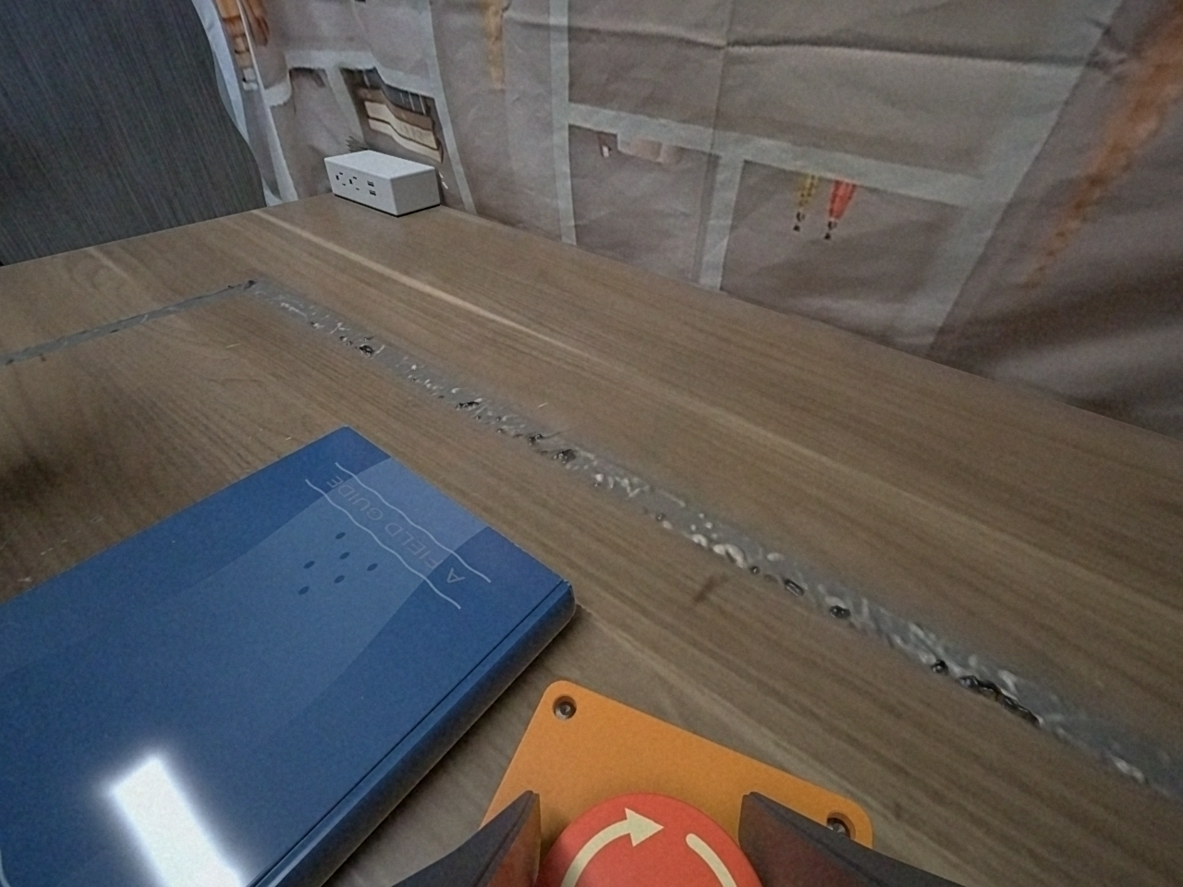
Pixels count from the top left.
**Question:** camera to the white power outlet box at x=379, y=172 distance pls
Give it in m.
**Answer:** Its depth is about 0.64 metres.

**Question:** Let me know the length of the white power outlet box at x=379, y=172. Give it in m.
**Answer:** Looks like 0.15 metres.

